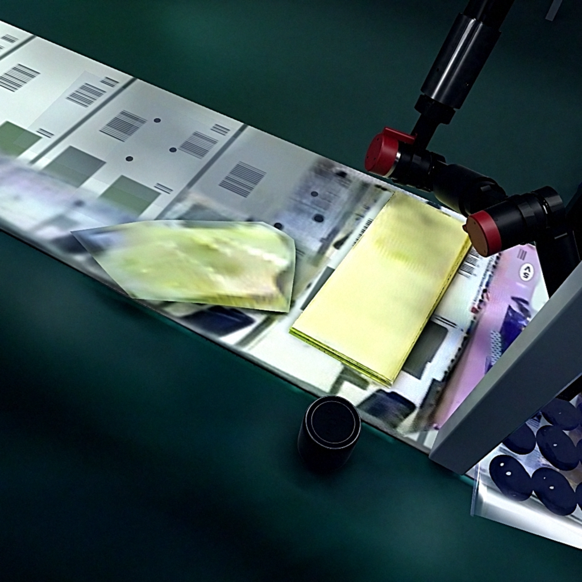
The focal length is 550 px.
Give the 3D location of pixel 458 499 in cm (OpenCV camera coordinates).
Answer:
(21.0, 26.1, 69.1)

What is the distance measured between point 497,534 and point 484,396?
0.778 feet

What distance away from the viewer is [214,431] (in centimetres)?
71.6

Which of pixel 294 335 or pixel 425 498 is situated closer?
pixel 425 498

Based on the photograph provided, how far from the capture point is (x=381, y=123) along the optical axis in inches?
88.70

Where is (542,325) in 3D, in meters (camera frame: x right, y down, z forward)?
(0.203, 0.028, 0.448)

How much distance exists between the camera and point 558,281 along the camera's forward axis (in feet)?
2.163

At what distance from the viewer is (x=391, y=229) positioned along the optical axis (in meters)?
0.908

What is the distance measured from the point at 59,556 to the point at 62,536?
20 mm

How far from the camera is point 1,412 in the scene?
0.708 m

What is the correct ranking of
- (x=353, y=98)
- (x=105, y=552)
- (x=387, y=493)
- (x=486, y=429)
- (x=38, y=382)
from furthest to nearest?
1. (x=353, y=98)
2. (x=38, y=382)
3. (x=387, y=493)
4. (x=105, y=552)
5. (x=486, y=429)

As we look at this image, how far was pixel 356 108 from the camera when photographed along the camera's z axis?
229.1cm

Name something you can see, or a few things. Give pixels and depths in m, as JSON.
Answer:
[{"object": "grey metal post", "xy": [533, 383], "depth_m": 0.491}, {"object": "yellow wrapping", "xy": [191, 256], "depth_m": 0.841}, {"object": "yellow rectangular slab", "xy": [369, 323], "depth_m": 0.804}, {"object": "black speaker", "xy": [322, 445], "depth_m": 0.629}]

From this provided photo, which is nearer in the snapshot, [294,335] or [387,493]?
[387,493]

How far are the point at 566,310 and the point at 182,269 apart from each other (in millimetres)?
553

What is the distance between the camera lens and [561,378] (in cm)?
46.9

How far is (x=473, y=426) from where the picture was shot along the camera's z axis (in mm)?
596

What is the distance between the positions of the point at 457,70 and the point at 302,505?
62.3 cm
